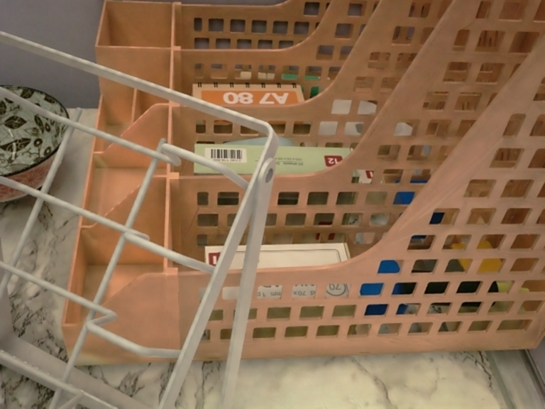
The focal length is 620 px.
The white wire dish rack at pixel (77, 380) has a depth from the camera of 38.9 cm.
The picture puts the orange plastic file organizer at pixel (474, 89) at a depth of 37.7 cm.
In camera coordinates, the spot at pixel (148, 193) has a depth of 41.0 cm.
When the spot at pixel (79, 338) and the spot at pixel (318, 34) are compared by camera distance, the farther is the spot at pixel (318, 34).
